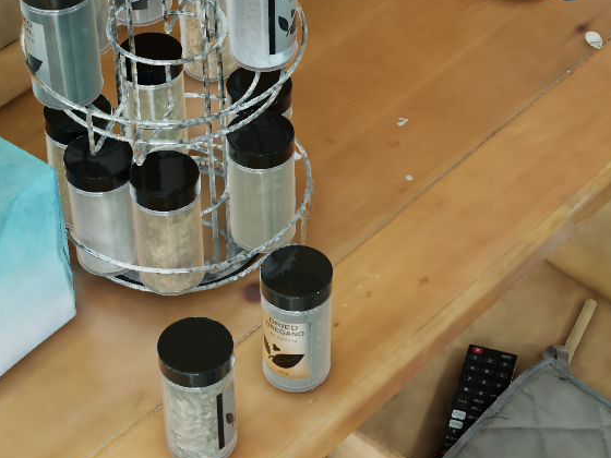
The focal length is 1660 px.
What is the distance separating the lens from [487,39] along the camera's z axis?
1.29 metres

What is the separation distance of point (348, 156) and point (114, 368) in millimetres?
251

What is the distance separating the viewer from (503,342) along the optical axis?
140.5 centimetres

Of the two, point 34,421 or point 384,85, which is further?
point 384,85

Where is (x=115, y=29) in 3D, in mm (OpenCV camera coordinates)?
(-116, -122, 1017)

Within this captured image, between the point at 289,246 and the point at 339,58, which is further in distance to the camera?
the point at 339,58

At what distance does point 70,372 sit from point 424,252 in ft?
0.83

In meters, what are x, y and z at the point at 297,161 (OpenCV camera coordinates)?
(-0.006, -0.048, 1.194)

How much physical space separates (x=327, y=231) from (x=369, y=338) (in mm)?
101

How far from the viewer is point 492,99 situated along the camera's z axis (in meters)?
1.24

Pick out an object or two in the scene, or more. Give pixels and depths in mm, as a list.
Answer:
- wire spice rack (218, 265): 1055 mm

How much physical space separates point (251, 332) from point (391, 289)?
100 mm

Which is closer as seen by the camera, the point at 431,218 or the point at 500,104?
the point at 431,218

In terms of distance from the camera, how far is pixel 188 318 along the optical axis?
0.97 metres

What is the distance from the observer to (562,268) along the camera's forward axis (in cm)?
146.1

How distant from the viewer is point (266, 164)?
104.7 centimetres

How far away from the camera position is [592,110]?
1.24 metres

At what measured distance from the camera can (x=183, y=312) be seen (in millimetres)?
1090
